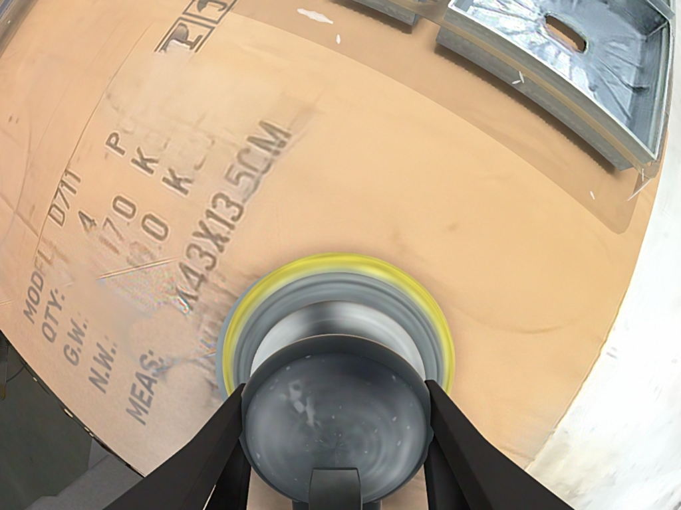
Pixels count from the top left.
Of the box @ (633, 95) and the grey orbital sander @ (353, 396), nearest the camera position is the grey orbital sander.
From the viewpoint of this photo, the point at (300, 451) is 8.5 cm away.
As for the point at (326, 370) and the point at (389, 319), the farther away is the point at (389, 319).
